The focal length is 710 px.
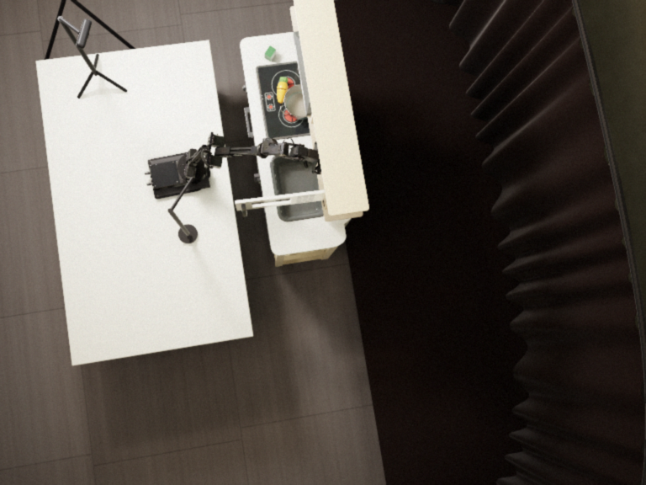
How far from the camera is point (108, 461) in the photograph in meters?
2.857

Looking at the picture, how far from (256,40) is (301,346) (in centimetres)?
124.6

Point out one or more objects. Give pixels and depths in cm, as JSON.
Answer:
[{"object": "microwave door", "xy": [320, 194], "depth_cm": 212.0}]

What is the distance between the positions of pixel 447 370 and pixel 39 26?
229.2 cm

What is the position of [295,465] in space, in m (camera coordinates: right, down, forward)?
(-0.112, 0.915, 2.914)

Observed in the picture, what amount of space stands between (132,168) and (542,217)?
1.558 metres

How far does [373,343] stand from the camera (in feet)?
9.836

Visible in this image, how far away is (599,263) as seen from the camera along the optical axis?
2312 mm

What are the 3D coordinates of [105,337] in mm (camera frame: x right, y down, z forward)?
(-766, 333, 2495)

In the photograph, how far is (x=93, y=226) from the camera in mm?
2542

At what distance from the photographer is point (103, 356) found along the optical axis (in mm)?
2486

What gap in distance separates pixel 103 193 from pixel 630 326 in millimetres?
1813

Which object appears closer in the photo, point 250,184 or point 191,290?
point 191,290

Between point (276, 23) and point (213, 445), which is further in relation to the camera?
point (276, 23)

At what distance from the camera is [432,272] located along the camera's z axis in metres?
3.058

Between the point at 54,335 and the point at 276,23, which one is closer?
the point at 54,335

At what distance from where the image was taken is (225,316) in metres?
2.538

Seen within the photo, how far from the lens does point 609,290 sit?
2.223 meters
